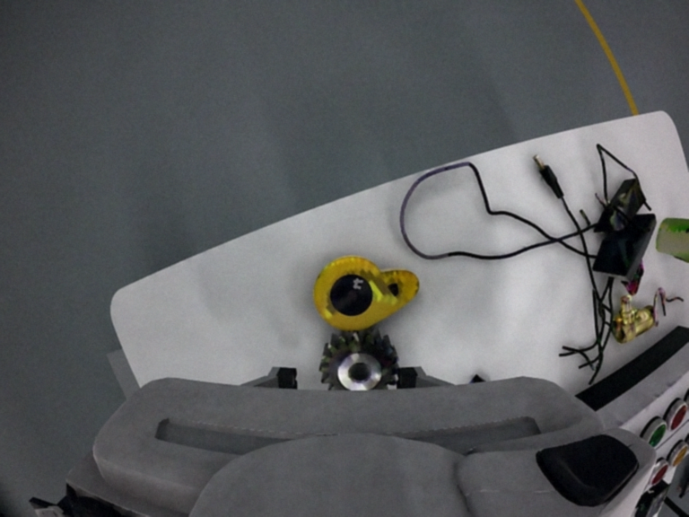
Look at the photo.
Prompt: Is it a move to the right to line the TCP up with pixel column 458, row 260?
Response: Yep.

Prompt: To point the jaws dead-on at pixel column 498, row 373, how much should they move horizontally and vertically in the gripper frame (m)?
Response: 0.115 meters right and 0.014 meters down.

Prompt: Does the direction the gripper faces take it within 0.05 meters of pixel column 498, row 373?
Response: Nope.

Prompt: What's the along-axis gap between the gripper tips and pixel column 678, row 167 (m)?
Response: 0.012 meters.

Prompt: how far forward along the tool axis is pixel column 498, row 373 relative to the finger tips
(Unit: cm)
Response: 2.1 centimeters.

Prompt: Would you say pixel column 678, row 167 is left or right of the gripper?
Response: Right.

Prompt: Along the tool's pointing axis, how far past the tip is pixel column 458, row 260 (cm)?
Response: 2.1 centimeters.

